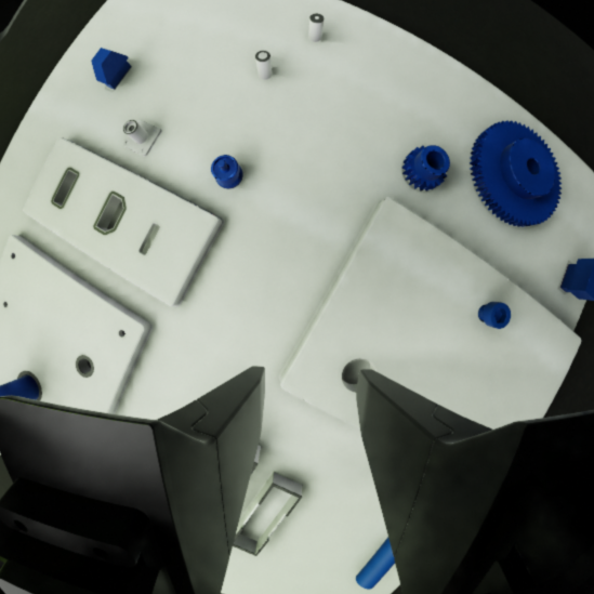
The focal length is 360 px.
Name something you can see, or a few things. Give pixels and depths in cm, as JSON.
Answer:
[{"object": "small blue block", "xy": [106, 73], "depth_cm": 15.3}, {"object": "blue rod", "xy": [368, 577], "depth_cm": 17.5}, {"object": "small blue stepped cylinder", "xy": [231, 171], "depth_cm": 16.2}, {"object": "large blue gear", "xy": [505, 167], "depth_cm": 16.1}]

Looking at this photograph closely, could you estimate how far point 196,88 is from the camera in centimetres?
17.2

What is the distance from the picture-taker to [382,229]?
0.164 meters

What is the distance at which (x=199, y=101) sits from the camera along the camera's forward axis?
0.566ft

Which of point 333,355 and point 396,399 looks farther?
point 333,355

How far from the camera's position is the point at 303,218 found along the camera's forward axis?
6.96 inches

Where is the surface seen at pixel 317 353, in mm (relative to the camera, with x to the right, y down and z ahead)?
(10, 26, 166)

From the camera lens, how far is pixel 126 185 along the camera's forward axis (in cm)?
16.6

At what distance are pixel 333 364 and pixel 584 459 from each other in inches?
5.18

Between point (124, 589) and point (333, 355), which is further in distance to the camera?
point (333, 355)

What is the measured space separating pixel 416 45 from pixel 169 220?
176 mm

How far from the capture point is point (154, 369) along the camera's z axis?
18.0 centimetres

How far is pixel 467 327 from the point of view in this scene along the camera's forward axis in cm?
16.7

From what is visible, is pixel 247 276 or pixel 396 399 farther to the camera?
pixel 247 276

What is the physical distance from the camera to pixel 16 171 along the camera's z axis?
17.2cm

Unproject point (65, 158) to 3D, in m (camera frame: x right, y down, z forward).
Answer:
(-0.131, -0.079, 0.164)

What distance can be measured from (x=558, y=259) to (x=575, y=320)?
1.65 inches

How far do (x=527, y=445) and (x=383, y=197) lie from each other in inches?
6.19
